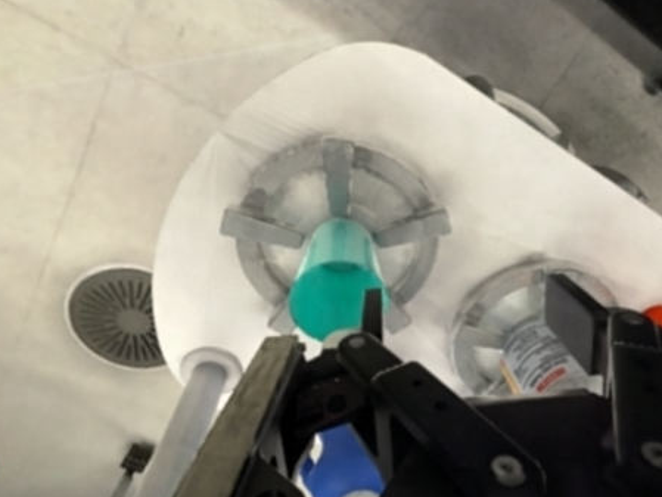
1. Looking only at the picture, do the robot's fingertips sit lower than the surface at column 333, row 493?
No.
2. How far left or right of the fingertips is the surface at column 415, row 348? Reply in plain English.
Centering the tool tip on the surface at column 415, row 348 calls for a sideways translation of 6 millimetres to the left.
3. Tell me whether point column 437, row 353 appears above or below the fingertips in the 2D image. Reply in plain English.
Point column 437, row 353 appears below the fingertips in the 2D image.
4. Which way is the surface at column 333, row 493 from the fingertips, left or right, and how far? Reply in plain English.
The left-right offset of the surface at column 333, row 493 with respect to the end effector is 59 millimetres to the left.
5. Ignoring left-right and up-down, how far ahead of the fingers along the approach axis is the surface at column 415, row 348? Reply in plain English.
Looking down the gripper's axis, the fingertips are behind the surface at column 415, row 348 by 127 millimetres.
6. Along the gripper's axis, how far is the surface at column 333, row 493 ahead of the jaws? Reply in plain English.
The remaining forward travel before the fingers are even with the surface at column 333, row 493 is 26 millimetres.
